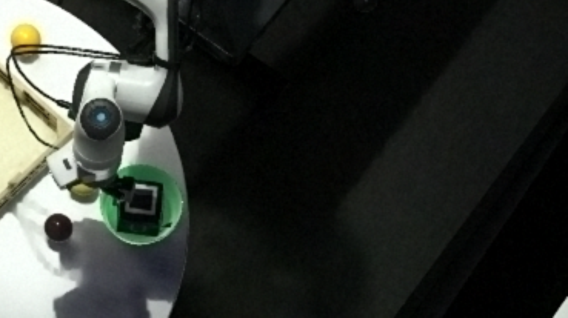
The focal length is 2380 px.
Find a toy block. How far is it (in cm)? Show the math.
Pixel: (142, 212)
Edge pixels: (143, 234), (146, 181)
Apparent span = √((146 − 143)² + (234 − 181)²) = 53 px
Real span ≈ 10.0 cm
Depth = focal length × real span / apparent span = 2380 × 10.0 / 53 = 449.1 cm
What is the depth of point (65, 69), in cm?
456.6
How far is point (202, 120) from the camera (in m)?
5.333
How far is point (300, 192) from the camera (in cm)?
525.7
